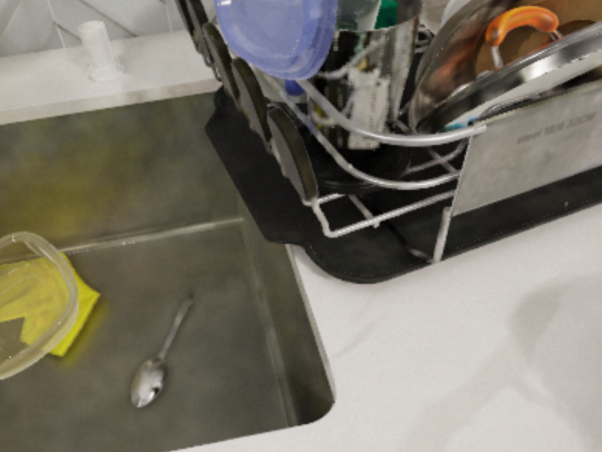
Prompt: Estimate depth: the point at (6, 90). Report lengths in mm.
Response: About 533 millimetres.

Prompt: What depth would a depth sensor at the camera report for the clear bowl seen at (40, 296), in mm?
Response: About 585 millimetres.

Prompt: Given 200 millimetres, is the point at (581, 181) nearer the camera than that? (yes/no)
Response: No.

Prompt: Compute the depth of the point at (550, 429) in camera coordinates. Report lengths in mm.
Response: About 279 millimetres.

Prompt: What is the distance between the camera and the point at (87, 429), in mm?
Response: About 497 millimetres.

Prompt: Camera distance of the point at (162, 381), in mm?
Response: About 532 millimetres.

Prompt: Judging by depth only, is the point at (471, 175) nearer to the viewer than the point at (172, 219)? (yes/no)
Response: Yes.

